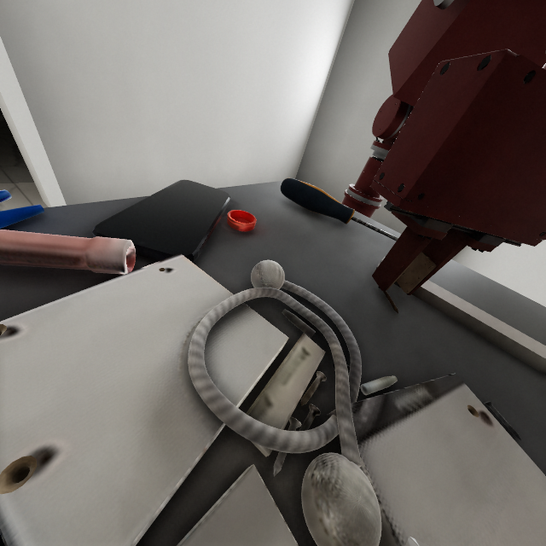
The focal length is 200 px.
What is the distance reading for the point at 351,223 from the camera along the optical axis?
35.8 cm

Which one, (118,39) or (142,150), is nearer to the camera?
(118,39)

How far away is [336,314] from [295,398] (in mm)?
76

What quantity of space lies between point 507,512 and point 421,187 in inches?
6.41

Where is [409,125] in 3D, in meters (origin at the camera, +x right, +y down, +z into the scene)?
(0.090, -0.097, 0.132)

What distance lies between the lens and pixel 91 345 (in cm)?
9.2

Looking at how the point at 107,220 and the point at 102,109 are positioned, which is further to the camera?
the point at 102,109

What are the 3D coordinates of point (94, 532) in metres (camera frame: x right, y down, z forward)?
(-0.051, 0.074, 0.057)

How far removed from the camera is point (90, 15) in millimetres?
961

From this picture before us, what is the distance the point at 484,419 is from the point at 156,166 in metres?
2.01

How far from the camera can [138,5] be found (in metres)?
1.05

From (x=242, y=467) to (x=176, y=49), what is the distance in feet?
6.60

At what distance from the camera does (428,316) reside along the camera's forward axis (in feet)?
0.68

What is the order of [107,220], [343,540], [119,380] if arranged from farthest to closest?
[107,220] → [119,380] → [343,540]

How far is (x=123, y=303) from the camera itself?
11.1 cm

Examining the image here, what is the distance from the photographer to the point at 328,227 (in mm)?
316

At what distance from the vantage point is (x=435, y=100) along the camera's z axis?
0.12 meters
